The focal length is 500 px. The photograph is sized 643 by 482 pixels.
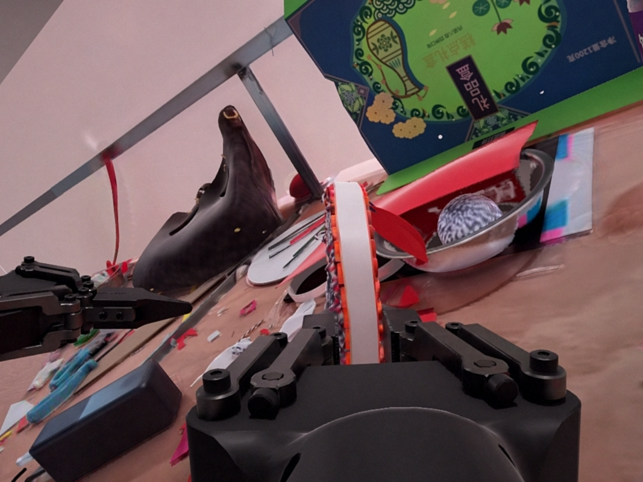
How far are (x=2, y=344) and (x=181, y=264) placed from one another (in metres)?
0.535

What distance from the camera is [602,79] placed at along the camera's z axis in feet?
1.901

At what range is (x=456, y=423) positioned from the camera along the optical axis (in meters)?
0.087

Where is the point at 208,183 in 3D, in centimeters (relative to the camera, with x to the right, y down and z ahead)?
(-24.6, -12.6, 109.4)

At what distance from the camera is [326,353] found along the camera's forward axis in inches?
6.37

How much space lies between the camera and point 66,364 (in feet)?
2.696

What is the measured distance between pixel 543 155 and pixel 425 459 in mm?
405

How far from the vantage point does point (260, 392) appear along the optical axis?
0.372 ft

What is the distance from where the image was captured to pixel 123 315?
32.1 cm

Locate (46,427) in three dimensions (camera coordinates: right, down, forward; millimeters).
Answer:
(-270, 183, 497)

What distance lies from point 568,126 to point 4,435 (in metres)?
0.848

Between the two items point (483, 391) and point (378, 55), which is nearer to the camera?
point (483, 391)

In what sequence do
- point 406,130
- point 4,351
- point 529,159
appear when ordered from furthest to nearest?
point 406,130 → point 529,159 → point 4,351

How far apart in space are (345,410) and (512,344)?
5.0 cm

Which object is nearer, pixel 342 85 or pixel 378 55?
pixel 378 55

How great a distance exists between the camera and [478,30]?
0.601m

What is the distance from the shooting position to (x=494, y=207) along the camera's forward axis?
0.399 metres

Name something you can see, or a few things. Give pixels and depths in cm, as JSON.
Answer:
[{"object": "red card sheet", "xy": [440, 181], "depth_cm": 48.7}, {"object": "black power bank", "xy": [101, 436], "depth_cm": 47.2}, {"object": "rounded woven block", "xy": [360, 221], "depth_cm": 20.4}, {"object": "cardboard strip", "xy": [128, 346], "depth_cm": 75.0}]
